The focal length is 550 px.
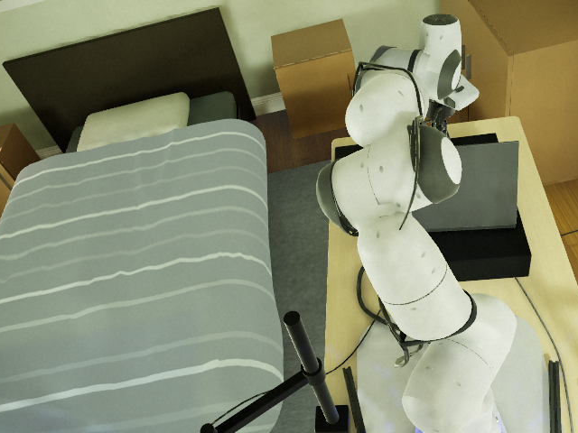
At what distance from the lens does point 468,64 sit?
2.753 meters

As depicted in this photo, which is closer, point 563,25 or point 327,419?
point 327,419

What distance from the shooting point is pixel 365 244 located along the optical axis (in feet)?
2.430

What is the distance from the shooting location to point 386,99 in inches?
30.83

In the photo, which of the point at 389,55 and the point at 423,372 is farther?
the point at 389,55

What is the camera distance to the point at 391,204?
751 millimetres

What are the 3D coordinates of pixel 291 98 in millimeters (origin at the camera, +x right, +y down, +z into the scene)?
(16, -693, 3205)

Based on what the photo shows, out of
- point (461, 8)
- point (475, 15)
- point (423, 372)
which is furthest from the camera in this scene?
point (461, 8)

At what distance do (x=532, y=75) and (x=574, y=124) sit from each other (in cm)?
39.1

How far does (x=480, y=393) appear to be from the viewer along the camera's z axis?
0.814m

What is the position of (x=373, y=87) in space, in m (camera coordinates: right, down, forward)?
(0.126, -0.191, 0.804)

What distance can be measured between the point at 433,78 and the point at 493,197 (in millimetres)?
425

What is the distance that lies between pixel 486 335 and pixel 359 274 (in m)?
0.651

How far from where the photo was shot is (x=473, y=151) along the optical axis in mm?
1275

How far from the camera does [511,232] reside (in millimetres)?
1365

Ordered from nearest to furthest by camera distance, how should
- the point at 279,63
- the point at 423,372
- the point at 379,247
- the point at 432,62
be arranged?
the point at 379,247 < the point at 423,372 < the point at 432,62 < the point at 279,63

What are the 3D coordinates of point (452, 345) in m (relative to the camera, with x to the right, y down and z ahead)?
(0.253, 0.201, 0.836)

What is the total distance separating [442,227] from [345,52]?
1876 millimetres

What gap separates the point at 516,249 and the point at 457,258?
0.470 ft

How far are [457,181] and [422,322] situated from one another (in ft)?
0.669

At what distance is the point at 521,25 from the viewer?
2.308 metres

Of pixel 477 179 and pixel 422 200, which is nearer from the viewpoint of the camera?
pixel 422 200

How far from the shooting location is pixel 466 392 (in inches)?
31.37
